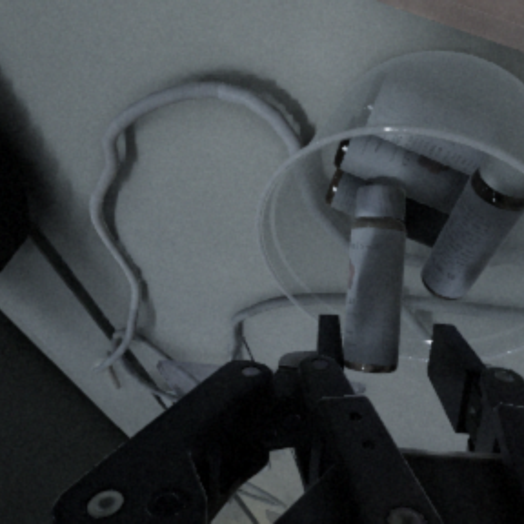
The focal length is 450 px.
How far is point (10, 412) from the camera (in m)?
0.563
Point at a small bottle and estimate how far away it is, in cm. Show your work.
Pixel: (368, 326)
Edge pixels: (369, 372), (382, 185)
Apparent size = √((382 - 369)² + (372 - 185)²) = 187 px
Real size ≈ 7.7 cm
Depth = focal length · real size / apparent size = 450 · 7.7 / 187 = 18.5 cm
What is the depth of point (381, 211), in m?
0.185
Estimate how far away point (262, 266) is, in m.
0.309
